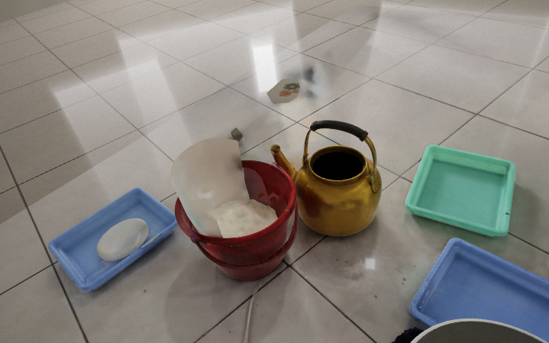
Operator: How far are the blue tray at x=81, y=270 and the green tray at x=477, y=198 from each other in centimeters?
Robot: 97.8 cm.
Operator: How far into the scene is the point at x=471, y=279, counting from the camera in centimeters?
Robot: 75.1 cm.
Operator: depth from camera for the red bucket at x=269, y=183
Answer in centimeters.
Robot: 83.8 cm.
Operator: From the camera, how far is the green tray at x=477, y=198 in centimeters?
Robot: 91.5 cm.
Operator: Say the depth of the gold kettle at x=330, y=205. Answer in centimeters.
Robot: 79.6 cm.
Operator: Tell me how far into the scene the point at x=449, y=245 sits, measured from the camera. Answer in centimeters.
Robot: 77.8 cm.
